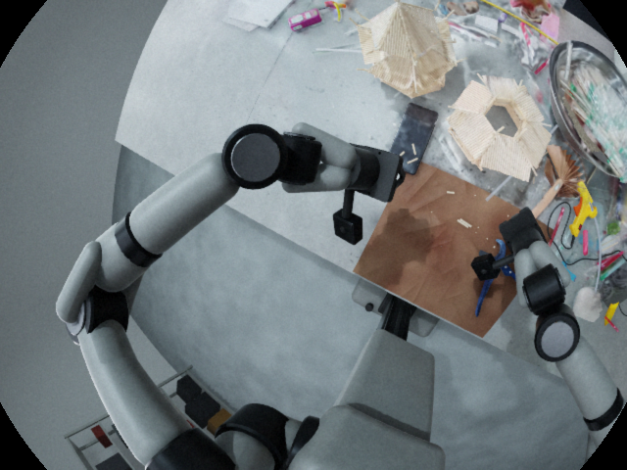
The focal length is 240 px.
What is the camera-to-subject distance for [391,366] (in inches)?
15.80

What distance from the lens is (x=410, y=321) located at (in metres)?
1.101

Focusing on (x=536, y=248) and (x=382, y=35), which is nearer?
(x=536, y=248)

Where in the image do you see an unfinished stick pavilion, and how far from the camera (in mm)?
[474,133], 364 mm

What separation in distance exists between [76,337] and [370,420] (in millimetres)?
379

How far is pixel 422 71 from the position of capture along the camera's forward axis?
0.375m

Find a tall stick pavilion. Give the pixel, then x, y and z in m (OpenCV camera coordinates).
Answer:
(403, 51), at (0.161, -0.330, 0.333)

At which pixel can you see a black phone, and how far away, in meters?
(420, 134), 0.494 meters

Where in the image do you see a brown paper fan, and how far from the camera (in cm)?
(562, 170), 34.7 cm

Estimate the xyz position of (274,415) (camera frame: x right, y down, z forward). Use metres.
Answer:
(-0.049, 0.228, 0.248)

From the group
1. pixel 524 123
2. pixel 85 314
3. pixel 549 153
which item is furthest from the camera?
pixel 549 153

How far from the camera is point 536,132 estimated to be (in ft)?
0.987

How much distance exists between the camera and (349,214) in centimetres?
34.0

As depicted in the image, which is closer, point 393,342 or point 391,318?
point 393,342

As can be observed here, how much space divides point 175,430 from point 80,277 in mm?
185

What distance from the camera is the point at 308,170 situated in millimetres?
264

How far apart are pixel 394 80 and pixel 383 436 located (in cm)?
59.7

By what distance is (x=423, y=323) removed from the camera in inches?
42.28

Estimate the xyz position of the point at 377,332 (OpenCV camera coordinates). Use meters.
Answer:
(0.145, 0.220, 0.510)

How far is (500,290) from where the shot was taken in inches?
18.15

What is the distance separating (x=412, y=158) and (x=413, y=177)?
46mm
